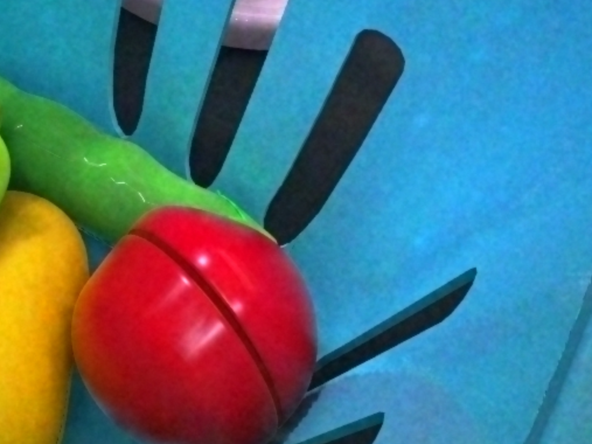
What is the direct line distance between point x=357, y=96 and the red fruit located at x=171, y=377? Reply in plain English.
Around 15.5 cm, point to point.

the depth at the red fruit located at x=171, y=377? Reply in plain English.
Its depth is about 15.0 cm.

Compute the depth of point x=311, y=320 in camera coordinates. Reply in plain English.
I'd estimate 16.9 cm.

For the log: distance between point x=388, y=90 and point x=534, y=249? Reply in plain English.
About 17.3 cm.

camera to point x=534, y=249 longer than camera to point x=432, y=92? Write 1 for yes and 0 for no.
0

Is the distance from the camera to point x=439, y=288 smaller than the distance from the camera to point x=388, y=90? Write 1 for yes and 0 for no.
1

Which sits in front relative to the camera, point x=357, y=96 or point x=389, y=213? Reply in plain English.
Closer: point x=389, y=213

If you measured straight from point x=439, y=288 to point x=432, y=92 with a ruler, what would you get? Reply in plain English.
It's about 4.3 cm.

